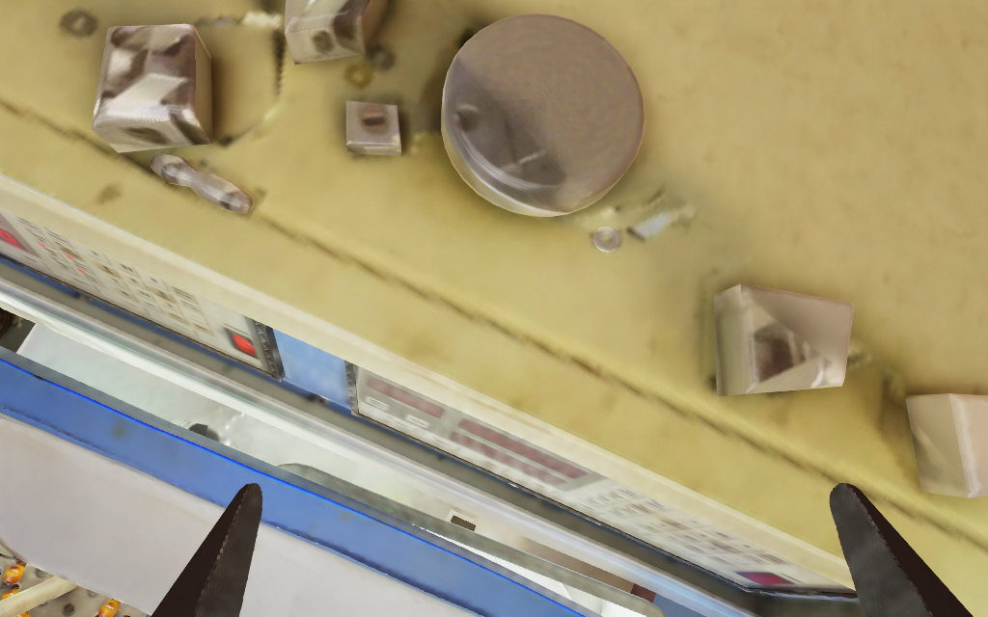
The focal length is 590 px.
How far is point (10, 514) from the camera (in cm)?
30.0
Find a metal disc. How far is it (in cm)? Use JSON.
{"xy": [550, 96], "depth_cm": 20.0}
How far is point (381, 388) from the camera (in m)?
0.274
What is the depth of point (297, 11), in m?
0.196
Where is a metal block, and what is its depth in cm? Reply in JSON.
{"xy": [130, 111], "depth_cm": 18.3}
